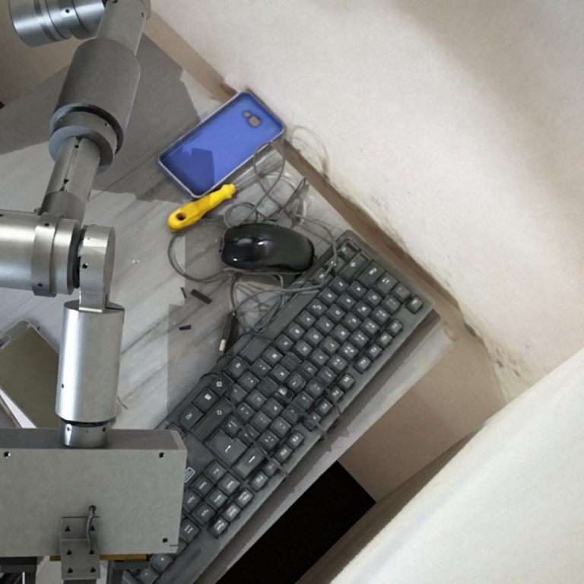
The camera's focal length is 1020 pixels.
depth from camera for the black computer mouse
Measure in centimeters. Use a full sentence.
Measured from the camera, the black computer mouse is 109.5 cm away.
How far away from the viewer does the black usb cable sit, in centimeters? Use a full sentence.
From the lens, the black usb cable is about 107.7 cm away.
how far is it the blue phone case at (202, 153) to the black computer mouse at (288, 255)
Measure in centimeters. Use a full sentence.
Between the blue phone case at (202, 153) and the black computer mouse at (288, 255), the distance is 16.9 cm.
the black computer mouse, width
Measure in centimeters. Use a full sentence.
Measured across, the black computer mouse comes to 5.2 cm.
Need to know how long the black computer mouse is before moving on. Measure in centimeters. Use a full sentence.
Based on the photo, the length of the black computer mouse is estimated at 10.1 cm.
